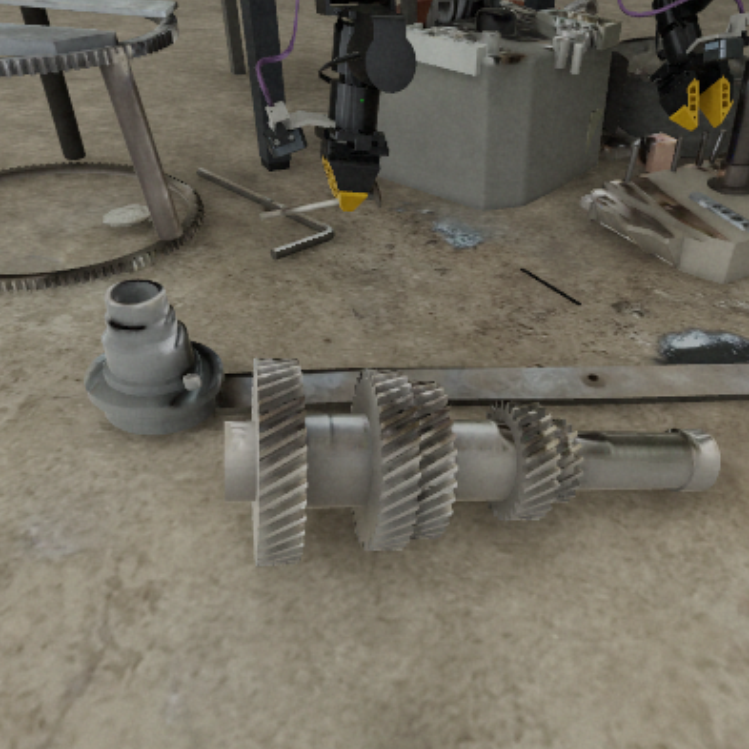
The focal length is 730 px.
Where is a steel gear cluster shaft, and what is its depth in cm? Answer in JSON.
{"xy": [519, 448], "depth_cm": 59.2}
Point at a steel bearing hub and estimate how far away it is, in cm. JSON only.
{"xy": [145, 332], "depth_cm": 66.8}
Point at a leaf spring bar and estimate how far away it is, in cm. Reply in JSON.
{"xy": [679, 387], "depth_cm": 82.9}
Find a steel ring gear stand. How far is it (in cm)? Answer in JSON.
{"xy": [80, 50], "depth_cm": 81.6}
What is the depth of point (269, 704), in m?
0.515
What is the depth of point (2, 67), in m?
0.771
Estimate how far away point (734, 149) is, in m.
1.139
